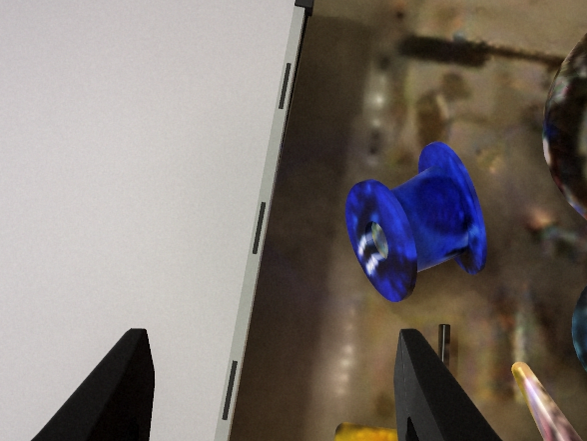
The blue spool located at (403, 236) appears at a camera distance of eight inches.
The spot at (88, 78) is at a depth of nine inches.
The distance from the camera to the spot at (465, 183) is nine inches.
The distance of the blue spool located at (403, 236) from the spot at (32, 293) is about four inches.
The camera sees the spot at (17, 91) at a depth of nine inches.
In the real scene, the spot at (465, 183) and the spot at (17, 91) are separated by six inches, point to point.
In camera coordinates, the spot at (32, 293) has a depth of eight inches.
